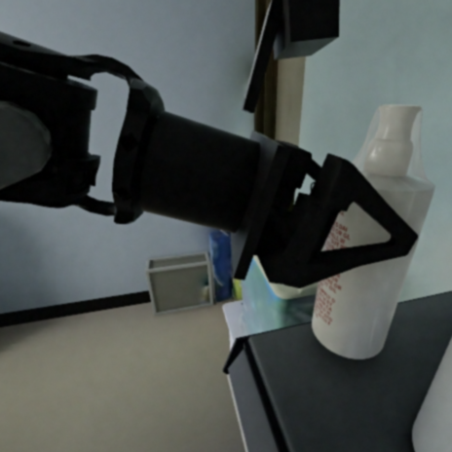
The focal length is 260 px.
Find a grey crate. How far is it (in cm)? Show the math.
Location: (174, 280)
Edges: (148, 287), (211, 278)
Size in the image = sqrt((211 - 148)**2 + (287 - 278)**2) = 64 px
Actual size ~ 42.9 cm
Distance = focal length * actual size / size in the image = 260 * 42.9 / 64 = 174.3 cm
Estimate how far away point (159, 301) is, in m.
1.869
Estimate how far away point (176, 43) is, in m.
1.438
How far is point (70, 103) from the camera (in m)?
0.122
